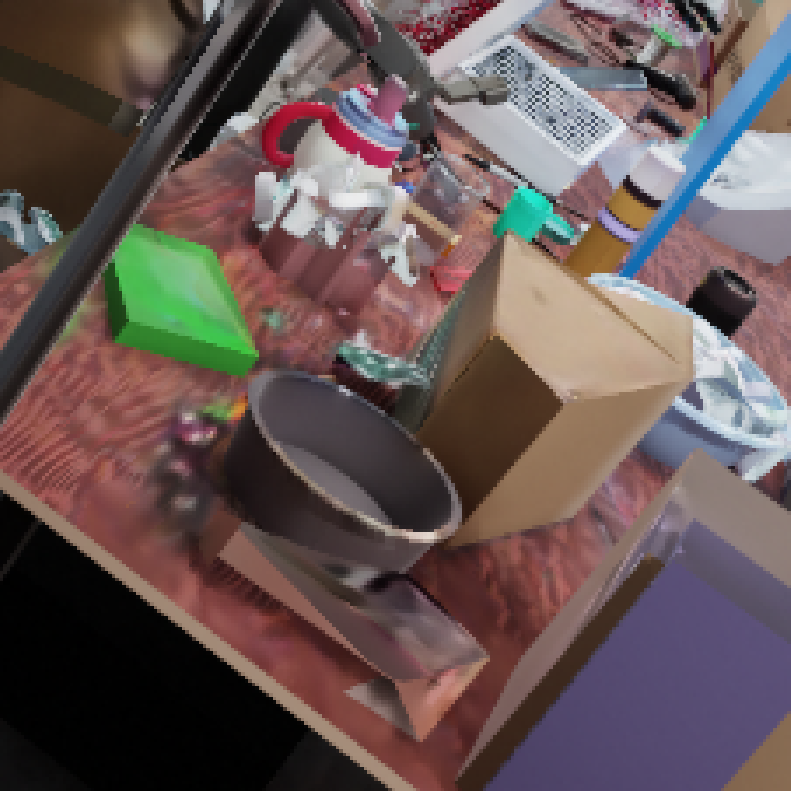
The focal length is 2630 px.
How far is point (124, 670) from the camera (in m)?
3.306
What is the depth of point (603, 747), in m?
2.382
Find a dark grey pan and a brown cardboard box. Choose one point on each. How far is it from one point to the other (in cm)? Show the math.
Dark grey pan: pixel (348, 481), depth ≈ 283.7 cm
Brown cardboard box: pixel (568, 393), depth ≈ 275.8 cm
Offset in the image plane ≈ 25.3 cm
Depth offset = 283.7 − 275.8 = 7.9 cm
Distance = √(offset in the image plane² + depth offset²) = √(25.3² + 7.9²) = 26.5 cm
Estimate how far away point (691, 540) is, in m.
2.375
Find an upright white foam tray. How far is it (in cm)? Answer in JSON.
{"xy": [495, 22], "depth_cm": 407.2}
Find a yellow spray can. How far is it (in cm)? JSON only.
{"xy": [603, 257], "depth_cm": 372.9}
